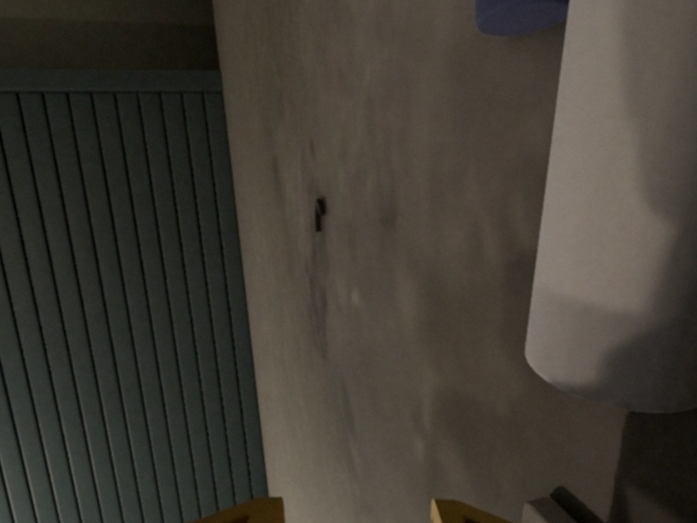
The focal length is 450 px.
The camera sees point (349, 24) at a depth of 14.0in.
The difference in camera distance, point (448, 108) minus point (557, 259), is 4.9in.
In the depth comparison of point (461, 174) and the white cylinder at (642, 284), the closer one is the white cylinder at (642, 284).
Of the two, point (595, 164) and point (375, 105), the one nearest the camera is point (595, 164).
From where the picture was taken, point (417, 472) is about 12.2in away.
